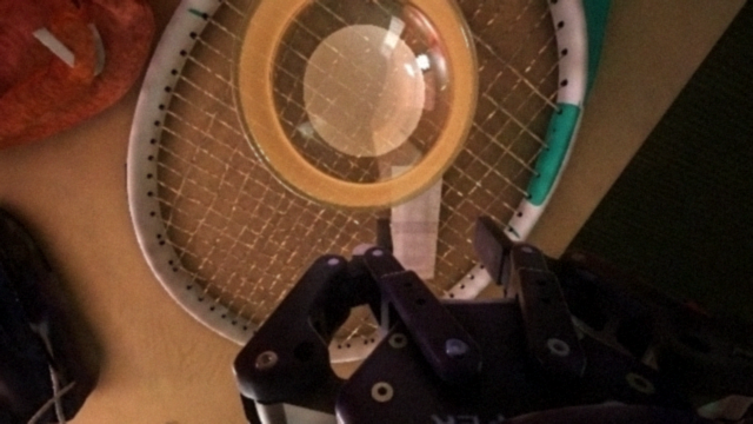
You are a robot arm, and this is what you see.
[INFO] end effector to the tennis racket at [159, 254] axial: 4 cm
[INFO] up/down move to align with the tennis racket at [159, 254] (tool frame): Down by 4 cm
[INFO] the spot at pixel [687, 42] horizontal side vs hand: Right
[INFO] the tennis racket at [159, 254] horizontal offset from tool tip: Left by 20 cm
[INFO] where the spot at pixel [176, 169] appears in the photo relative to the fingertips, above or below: Above
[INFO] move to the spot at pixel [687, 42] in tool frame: Right by 17 cm / up by 10 cm / forward by 6 cm
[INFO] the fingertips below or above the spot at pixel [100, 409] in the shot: Above
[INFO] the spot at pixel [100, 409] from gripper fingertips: 42 cm
